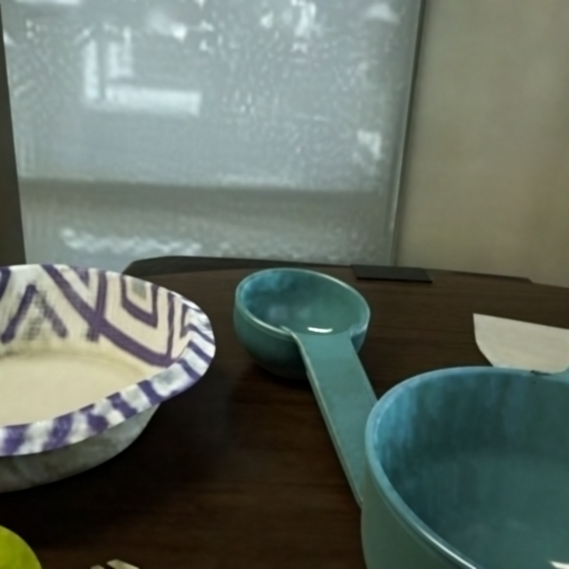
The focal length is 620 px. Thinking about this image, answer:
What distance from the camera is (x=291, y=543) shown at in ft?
0.617

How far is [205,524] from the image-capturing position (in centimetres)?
19.3

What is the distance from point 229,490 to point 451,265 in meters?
1.469

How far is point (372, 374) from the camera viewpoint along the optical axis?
11.53 inches

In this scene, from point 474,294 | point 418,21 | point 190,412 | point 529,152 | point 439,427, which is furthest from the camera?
point 529,152

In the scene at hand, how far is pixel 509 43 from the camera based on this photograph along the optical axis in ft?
4.640

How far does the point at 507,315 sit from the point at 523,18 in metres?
1.259

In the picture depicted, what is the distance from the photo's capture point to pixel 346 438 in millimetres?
218

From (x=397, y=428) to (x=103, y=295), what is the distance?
167mm

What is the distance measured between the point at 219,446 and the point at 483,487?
0.095m

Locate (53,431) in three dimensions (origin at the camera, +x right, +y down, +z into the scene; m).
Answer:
(-0.065, 0.041, 0.175)

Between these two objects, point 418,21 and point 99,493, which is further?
point 418,21

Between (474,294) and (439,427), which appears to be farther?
(474,294)

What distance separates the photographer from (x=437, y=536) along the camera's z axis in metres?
0.116

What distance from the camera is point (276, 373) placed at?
0.276m

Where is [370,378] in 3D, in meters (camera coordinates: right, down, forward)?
(0.040, 0.044, 0.289)

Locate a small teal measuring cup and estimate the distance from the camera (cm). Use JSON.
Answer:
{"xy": [275, 307], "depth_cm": 31.5}

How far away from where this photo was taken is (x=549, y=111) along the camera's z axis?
4.801ft
